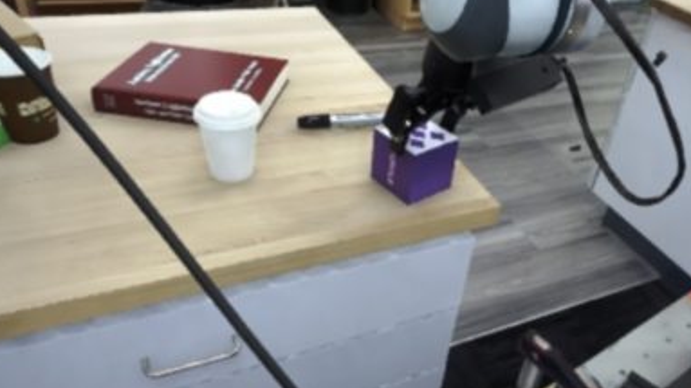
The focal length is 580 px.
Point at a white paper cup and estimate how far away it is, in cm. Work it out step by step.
Location: (231, 166)
Edge pixels: (207, 154), (254, 151)
Span in pixels = √((254 - 207)² + (154 - 151)²) = 47 px
Real span ≈ 5.7 cm
Depth = focal length × real span / span in pixels = 580 × 5.7 / 47 = 70.3 cm
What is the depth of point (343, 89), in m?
1.031
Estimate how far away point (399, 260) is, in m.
0.771
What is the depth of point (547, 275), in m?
2.012
